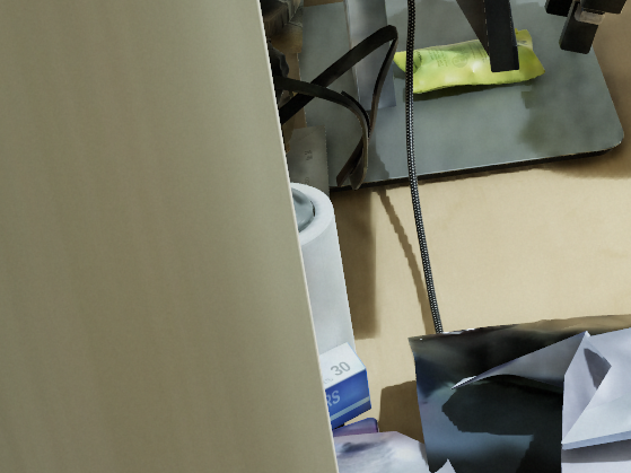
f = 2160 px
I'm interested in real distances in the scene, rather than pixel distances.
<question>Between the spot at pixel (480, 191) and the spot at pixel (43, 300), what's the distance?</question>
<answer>Somewhere around 24.3 inches.</answer>
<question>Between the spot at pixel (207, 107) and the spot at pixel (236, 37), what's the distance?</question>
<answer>Somewhere around 1.2 inches.</answer>
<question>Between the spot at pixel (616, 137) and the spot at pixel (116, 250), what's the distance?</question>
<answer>Somewhere around 26.4 inches.</answer>
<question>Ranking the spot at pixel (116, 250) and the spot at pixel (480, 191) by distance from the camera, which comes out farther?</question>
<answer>The more distant is the spot at pixel (480, 191).</answer>
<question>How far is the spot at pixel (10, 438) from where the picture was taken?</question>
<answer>34.1 inches, roughly.</answer>
